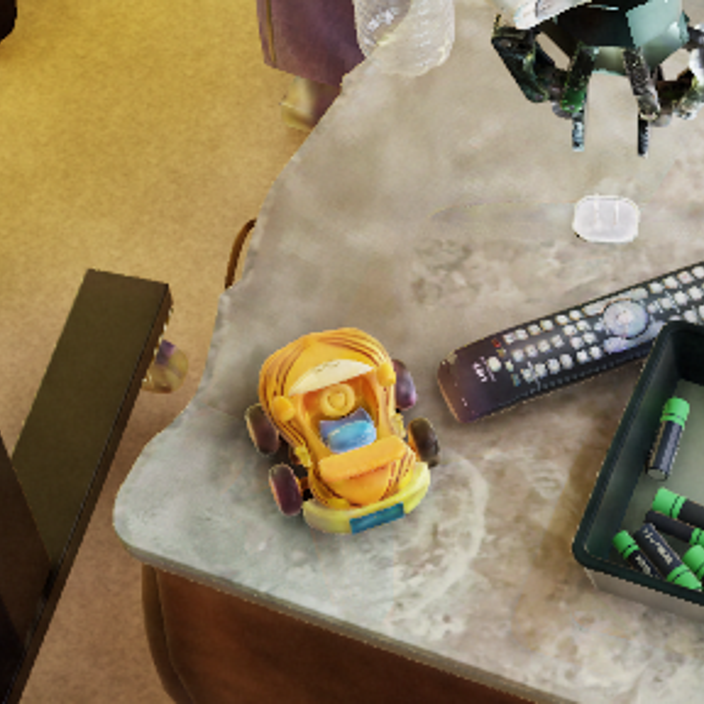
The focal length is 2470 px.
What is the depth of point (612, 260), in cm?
152.2
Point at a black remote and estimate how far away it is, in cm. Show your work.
Pixel: (627, 331)
Edge pixels: (598, 298), (623, 368)
Span in the image = √((623 - 598)² + (368 - 298)²) = 74 px
Real span ≈ 4.6 cm
Distance = focal length · real span / span in the image = 2470 · 4.6 / 74 = 153.5 cm
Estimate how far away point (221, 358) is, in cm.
148.0
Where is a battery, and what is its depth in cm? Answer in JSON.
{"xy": [666, 568], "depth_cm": 138.6}
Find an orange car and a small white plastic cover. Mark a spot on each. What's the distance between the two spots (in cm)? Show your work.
Orange car: pixel (363, 475), depth ≈ 137.9 cm
Small white plastic cover: pixel (612, 213), depth ≈ 153.9 cm
Difference in the image plane ≈ 20.8 cm
Depth difference = 153.9 - 137.9 = 16.0 cm
Distance = √(difference in the image plane² + depth difference²) = √(20.8² + 16.0²) = 26.2 cm
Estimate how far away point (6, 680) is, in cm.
184.2
